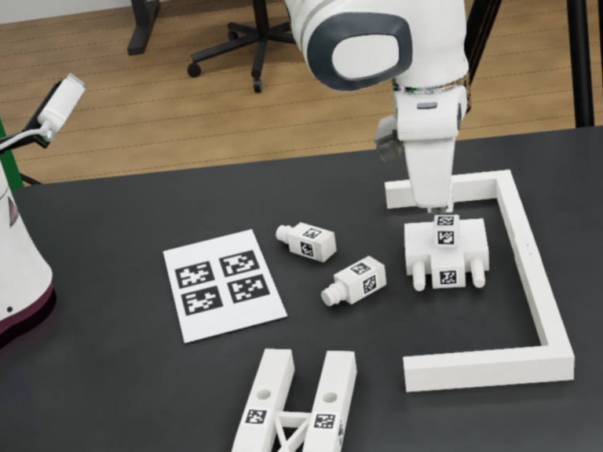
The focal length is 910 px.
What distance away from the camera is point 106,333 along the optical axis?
1113mm

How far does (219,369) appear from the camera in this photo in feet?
3.370

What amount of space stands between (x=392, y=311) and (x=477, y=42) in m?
0.810

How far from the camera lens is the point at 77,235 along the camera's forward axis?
1.319 m

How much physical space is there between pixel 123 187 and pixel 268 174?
23.4cm

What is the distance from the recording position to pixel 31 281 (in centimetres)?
112.2

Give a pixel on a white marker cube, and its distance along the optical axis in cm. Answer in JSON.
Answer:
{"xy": [445, 224], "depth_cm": 110.6}

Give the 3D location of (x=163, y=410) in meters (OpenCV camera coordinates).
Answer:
(-0.150, 0.201, 0.982)

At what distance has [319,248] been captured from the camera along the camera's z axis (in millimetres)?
1170

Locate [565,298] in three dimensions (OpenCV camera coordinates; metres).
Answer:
(0.306, 0.084, 1.056)

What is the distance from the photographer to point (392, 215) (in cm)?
125.5

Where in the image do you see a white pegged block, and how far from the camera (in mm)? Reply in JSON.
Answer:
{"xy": [447, 259], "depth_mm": 1097}

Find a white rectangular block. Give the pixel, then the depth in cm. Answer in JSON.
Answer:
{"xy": [374, 279], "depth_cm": 110.3}

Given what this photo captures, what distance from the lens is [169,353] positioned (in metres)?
1.064

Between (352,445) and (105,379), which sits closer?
(352,445)

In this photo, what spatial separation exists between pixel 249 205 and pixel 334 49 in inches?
17.09

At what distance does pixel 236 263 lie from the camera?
1.200m

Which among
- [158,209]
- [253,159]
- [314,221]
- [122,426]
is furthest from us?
[253,159]

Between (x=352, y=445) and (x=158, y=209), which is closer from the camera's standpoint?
(x=352, y=445)

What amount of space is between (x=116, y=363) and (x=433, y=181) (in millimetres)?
425
